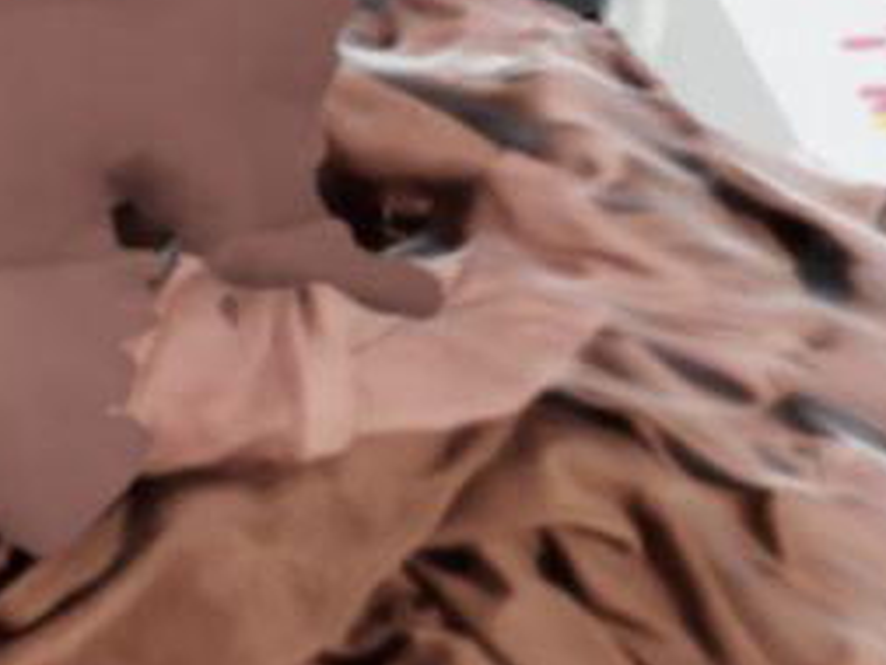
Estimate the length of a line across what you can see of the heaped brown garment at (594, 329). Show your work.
Actual span ≈ 13.6 cm
Opposite edges: (389, 193), (818, 477)
Span in pixels = sqrt((818 - 389)^2 + (477 - 193)^2) = 514 px
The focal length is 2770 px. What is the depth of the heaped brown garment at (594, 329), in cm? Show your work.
Depth = focal length * actual span / span in pixels = 2770 * 13.6 / 514 = 73.3 cm
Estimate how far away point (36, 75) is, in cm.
66.5
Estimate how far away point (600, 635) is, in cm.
65.1
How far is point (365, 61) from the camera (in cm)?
79.6
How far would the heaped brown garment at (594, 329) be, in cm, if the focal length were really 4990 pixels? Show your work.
Depth = focal length * actual span / span in pixels = 4990 * 13.6 / 514 = 132.0 cm
